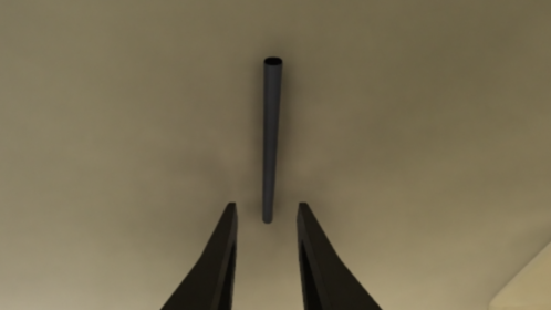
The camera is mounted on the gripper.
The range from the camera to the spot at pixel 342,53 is 0.075 metres.
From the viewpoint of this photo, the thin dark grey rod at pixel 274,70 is 0.071 metres away.
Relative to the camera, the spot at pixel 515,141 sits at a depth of 0.102 metres.
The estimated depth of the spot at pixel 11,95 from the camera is 0.080 metres.
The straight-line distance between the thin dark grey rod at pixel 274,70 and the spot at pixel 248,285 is 0.185 metres.
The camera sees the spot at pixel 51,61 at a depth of 0.073 metres.
